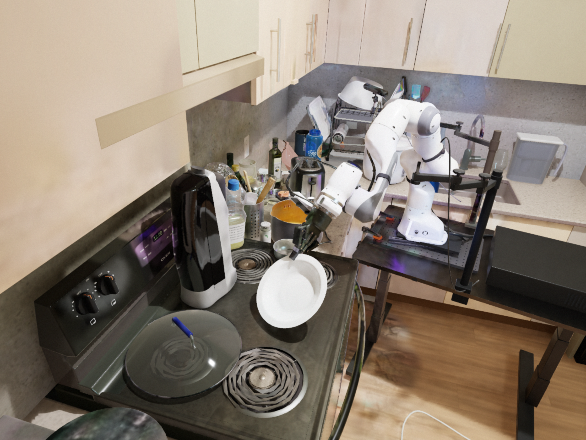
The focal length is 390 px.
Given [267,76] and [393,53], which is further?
[393,53]

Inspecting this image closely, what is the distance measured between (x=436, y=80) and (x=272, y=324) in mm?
1939

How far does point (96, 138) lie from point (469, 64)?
6.669 ft

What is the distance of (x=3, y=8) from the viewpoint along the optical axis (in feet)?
1.381

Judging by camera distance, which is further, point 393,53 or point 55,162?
point 393,53

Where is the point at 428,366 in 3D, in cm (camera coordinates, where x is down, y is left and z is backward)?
(79.7, -73.7, -215.1)

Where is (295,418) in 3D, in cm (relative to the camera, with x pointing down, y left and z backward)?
(46.4, -0.6, -92.3)

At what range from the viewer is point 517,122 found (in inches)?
93.92

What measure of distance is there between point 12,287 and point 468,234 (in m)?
1.794

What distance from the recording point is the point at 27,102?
46.6 cm

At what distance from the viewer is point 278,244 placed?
1518 millimetres

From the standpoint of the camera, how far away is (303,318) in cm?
110.5

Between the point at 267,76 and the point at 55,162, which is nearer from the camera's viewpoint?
the point at 55,162

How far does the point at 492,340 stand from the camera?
7.682ft

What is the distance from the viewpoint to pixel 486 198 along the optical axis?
1.368 metres

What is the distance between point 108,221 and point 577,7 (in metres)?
2.216

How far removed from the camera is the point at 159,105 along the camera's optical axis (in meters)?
0.722
